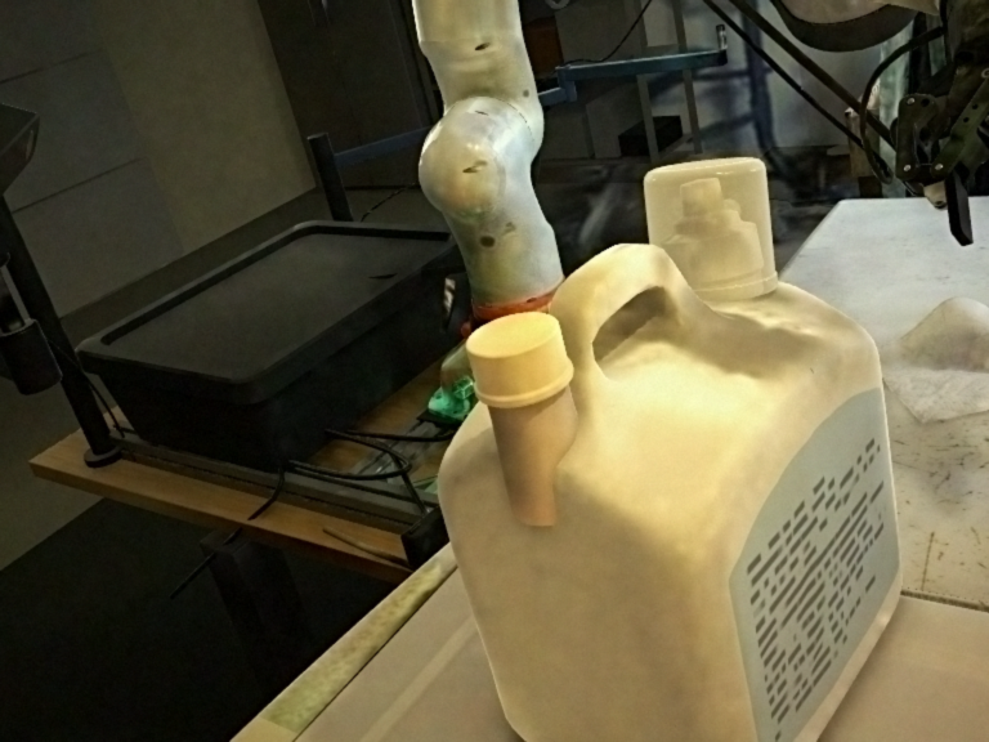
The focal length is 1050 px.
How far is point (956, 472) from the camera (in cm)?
82.7
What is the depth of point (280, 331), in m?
1.344
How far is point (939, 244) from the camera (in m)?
1.196
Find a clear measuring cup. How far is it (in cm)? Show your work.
Pixel: (690, 223)
Endpoints: (702, 161), (718, 302)
Size in pixels = √((718 − 702)² + (302 − 161)²) = 142 px
Real size ≈ 7.3 cm
Depth = focal length × real size ÷ size in pixels = 1050 × 7.3 ÷ 142 = 54.0 cm
